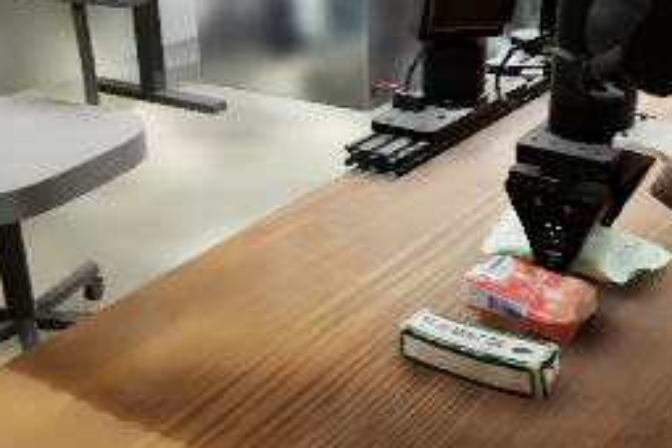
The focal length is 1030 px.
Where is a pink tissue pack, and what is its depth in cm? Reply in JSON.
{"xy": [552, 312], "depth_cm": 64.1}
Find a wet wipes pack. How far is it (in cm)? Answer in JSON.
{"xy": [604, 243], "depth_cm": 71.3}
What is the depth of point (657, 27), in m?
0.564
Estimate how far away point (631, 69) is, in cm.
57.3
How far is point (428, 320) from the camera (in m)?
0.634
